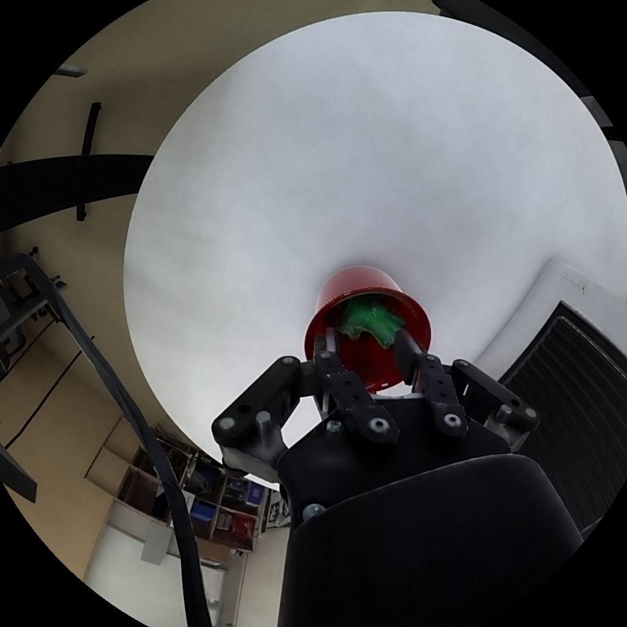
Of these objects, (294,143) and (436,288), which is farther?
(436,288)

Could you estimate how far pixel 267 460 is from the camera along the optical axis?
67mm

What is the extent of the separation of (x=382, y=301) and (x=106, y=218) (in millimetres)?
1379

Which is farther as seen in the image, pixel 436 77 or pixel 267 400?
pixel 436 77

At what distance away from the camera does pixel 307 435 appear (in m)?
0.073

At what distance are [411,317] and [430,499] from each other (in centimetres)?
16.3

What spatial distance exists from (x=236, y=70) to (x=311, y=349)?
9.61 inches

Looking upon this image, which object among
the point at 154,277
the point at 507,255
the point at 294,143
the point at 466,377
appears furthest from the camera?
the point at 154,277

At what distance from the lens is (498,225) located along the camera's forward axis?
0.178 metres

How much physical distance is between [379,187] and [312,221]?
6.3 centimetres

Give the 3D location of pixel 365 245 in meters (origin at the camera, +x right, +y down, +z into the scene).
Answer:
(0.044, -0.058, 0.200)

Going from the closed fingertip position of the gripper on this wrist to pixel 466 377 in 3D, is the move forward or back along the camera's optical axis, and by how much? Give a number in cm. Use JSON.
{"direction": "back", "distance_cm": 6.5}

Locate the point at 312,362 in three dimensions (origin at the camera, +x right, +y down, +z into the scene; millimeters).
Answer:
(0, 25, 124)

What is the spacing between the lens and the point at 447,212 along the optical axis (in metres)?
0.180

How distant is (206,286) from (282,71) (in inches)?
8.39

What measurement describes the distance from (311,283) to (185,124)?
192mm

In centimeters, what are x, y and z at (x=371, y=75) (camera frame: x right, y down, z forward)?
(4.7, -19.3, 12.6)

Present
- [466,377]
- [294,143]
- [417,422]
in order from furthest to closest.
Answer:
[294,143] > [466,377] > [417,422]

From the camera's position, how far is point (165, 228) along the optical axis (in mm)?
198

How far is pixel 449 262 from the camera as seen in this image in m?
0.201

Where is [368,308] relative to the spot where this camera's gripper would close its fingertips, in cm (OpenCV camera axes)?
(0.7, -2.4, 1.8)

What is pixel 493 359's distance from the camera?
0.227m

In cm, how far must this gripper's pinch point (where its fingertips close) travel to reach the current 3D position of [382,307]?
3.5

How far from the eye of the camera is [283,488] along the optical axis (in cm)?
6.6

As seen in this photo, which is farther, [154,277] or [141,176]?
[141,176]

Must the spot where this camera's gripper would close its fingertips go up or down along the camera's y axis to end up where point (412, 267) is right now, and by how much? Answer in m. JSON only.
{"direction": "up", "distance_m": 0.061}

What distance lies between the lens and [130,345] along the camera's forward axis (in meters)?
1.244
